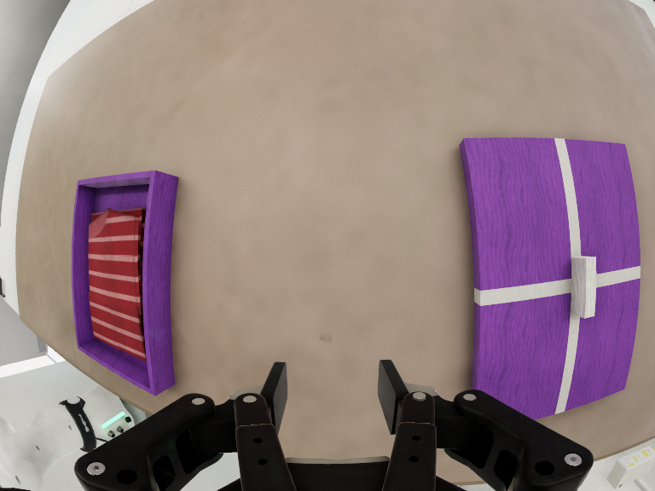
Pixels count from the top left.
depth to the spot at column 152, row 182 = 28.1 cm
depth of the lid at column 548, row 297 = 21.1 cm
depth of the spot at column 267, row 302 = 29.4 cm
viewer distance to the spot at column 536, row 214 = 21.5 cm
